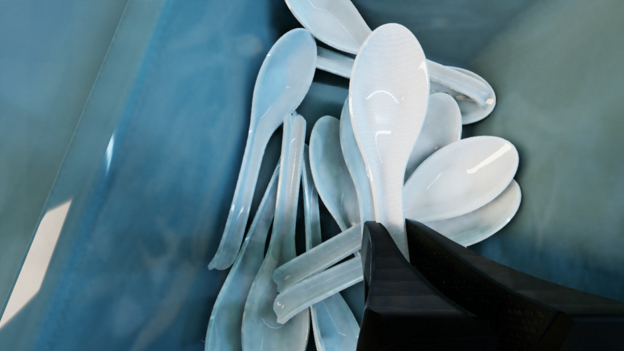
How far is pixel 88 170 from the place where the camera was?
0.075m

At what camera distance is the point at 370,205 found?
14.8 centimetres

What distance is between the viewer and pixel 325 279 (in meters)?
0.133

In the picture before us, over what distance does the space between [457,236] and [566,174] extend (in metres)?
0.061

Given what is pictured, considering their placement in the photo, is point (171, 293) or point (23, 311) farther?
point (171, 293)

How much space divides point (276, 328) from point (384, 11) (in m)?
0.223

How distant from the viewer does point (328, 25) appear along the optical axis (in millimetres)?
167

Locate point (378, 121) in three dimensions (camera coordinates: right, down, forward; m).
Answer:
(0.035, -0.028, 0.126)

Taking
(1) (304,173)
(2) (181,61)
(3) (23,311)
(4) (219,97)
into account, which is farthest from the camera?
(1) (304,173)

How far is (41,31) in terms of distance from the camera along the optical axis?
91 mm

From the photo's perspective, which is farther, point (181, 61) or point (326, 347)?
point (326, 347)

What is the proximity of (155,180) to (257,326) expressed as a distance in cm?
10.5

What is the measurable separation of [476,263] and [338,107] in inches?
5.43

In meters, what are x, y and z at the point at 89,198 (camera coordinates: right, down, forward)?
(-0.070, 0.007, 0.074)

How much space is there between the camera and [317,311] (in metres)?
0.146

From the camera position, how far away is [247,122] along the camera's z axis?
0.160 metres

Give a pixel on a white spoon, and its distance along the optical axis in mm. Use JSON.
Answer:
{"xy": [393, 99], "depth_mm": 126}

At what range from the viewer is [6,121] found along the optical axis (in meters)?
0.089
